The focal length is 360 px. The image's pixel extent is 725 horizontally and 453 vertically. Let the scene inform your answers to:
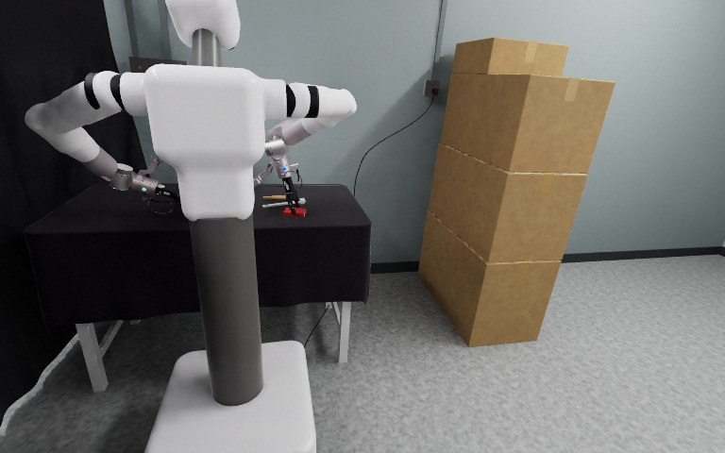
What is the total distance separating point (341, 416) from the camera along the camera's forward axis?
147.6 centimetres

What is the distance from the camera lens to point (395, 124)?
7.243 feet

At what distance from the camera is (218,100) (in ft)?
2.757

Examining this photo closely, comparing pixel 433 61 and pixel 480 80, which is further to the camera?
pixel 433 61

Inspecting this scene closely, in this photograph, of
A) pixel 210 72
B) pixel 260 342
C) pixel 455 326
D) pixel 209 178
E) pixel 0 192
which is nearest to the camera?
pixel 210 72

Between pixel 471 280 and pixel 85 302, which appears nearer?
pixel 85 302

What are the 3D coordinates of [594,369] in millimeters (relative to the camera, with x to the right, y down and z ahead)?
(1171, 723, 1836)

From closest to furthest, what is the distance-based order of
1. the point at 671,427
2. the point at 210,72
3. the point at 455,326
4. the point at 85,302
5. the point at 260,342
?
the point at 210,72
the point at 260,342
the point at 85,302
the point at 671,427
the point at 455,326

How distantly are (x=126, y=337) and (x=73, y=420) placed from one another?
0.478 meters

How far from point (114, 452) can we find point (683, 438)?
220.6 cm

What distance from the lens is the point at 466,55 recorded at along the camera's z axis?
1944 mm

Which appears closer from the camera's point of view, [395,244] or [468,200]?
[468,200]

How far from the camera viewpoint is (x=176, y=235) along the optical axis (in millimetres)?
1274

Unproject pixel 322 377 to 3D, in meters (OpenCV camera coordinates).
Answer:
(-0.183, 0.692, 1.659)

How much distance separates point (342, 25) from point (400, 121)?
0.616m

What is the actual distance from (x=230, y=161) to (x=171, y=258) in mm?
600

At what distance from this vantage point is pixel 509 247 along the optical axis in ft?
5.694

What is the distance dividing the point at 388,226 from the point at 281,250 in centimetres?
119.5

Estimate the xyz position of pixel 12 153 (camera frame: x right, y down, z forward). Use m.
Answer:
(-1.368, -0.286, 1.421)

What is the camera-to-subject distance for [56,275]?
1.225 m

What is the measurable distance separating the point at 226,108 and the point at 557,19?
7.295ft

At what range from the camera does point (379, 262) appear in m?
2.573

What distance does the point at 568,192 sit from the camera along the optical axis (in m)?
1.685
